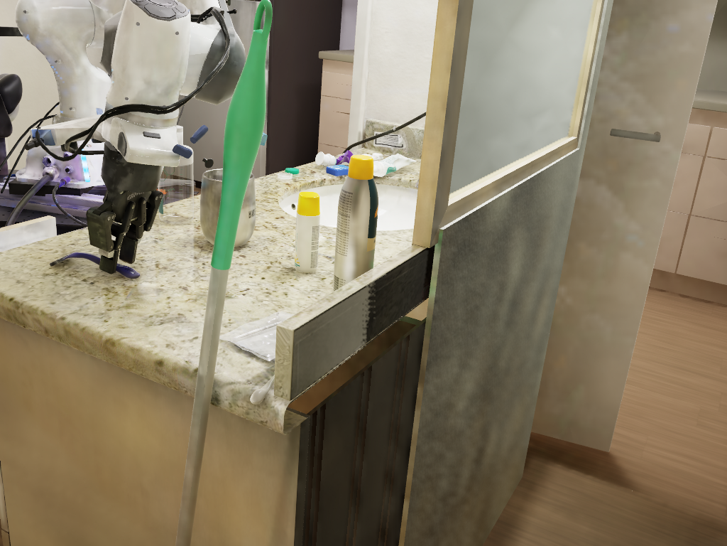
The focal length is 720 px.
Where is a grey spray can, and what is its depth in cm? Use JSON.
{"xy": [356, 205], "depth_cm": 90.4}
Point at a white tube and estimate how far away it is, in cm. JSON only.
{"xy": [396, 163], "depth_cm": 167.4}
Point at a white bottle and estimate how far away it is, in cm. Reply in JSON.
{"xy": [307, 232], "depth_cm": 102.8}
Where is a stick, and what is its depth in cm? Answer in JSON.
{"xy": [246, 110], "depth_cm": 60.9}
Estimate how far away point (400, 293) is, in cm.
91.3
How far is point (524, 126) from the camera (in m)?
1.246
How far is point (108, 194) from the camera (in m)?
0.910
